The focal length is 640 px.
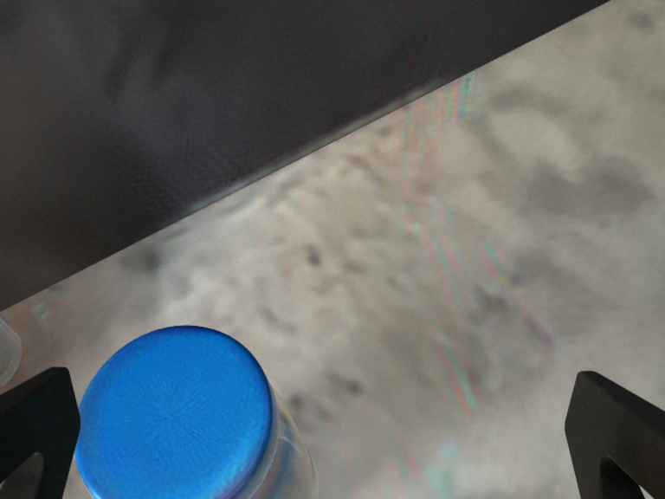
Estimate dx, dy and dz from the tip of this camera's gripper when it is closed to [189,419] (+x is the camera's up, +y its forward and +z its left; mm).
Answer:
(-23, 69, 40)

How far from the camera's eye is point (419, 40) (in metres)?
0.378

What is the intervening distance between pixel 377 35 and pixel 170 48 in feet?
0.391

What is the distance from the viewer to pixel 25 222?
32.9cm

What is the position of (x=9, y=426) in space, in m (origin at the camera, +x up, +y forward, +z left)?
(-0.025, 0.092, 0.046)

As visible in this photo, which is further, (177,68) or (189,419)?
(177,68)

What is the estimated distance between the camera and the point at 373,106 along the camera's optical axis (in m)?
0.394

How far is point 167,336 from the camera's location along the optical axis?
19.8 centimetres

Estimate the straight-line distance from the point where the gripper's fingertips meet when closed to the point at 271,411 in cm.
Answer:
7.4

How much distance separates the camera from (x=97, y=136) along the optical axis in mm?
318

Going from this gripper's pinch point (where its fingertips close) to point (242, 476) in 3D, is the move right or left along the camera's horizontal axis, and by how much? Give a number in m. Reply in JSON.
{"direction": "left", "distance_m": 0.023}

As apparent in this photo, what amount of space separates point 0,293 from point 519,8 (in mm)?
349

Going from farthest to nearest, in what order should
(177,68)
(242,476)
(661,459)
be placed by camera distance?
1. (177,68)
2. (242,476)
3. (661,459)

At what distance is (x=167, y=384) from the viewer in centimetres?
19.0

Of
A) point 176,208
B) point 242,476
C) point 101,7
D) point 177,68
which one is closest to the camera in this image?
point 242,476

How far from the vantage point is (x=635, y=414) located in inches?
3.64

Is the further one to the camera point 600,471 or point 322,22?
point 322,22

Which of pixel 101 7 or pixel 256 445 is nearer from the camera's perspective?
pixel 256 445

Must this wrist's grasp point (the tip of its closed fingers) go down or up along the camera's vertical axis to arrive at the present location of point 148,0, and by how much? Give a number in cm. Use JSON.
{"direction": "up", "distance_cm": 13.8}

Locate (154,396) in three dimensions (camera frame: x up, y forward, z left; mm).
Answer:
(-43, 189, 52)

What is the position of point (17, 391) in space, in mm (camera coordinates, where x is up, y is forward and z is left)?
(-22, 99, 49)

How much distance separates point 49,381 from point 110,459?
0.087 meters

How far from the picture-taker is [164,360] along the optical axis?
0.194 meters

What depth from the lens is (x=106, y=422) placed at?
0.186 meters

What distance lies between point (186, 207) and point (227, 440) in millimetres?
215

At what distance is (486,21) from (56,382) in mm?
358
